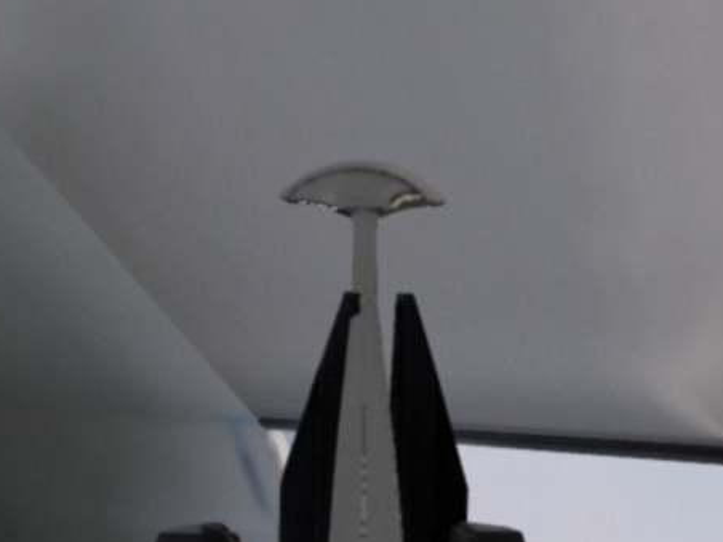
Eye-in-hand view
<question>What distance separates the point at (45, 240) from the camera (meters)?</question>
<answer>Depth: 2.005m.</answer>
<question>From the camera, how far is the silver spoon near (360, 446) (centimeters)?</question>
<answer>The camera is 20.9cm from the silver spoon near (360, 446).</answer>
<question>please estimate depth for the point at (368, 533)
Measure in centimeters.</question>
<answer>Estimated at 19.2cm.</answer>
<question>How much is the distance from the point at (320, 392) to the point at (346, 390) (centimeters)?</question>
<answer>Approximately 1.6cm.</answer>
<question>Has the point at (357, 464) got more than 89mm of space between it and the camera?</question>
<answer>Yes</answer>
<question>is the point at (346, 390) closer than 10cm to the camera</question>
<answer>No</answer>
